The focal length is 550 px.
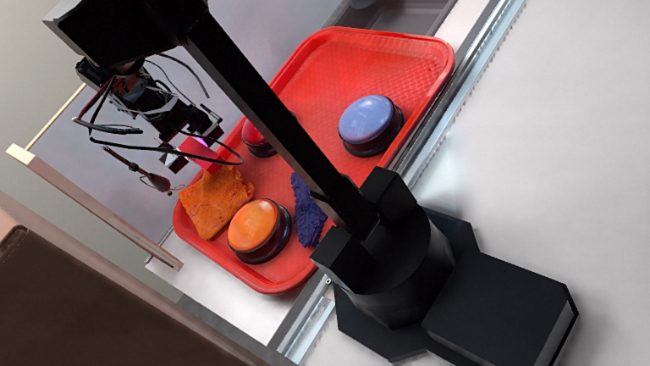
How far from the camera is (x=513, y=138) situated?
583mm

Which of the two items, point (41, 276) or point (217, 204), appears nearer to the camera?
point (41, 276)

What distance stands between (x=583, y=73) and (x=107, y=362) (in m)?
0.537

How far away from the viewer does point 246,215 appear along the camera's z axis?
64.5 cm

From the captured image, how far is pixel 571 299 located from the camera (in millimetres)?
447

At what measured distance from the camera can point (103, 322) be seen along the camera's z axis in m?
0.411

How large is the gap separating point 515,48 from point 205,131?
1.288ft

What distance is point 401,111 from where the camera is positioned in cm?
66.1

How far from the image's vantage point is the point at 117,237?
159.4 cm

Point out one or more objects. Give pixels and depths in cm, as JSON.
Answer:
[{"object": "orange button", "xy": [252, 228], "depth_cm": 63.1}, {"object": "blue button", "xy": [382, 127], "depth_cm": 63.1}]

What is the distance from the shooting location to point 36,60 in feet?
4.399

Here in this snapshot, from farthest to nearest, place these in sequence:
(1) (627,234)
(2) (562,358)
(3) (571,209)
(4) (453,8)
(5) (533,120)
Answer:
(4) (453,8)
(5) (533,120)
(3) (571,209)
(1) (627,234)
(2) (562,358)

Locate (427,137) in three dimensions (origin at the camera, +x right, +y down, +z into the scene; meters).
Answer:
(0.120, -0.053, 0.640)

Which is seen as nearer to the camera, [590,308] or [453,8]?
[590,308]

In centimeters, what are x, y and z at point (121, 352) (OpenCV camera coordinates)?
(-15.8, 13.1, 42.8)

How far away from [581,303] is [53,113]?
1332 mm

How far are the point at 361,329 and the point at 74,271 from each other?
26.4cm

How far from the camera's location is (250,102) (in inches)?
14.08
